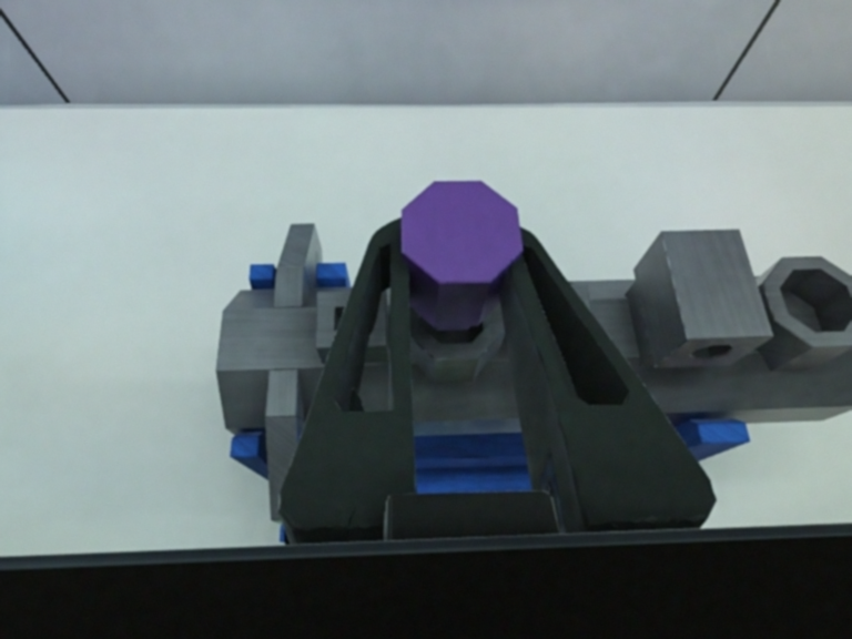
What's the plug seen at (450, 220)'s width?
23 millimeters
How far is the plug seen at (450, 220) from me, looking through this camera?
109 millimeters
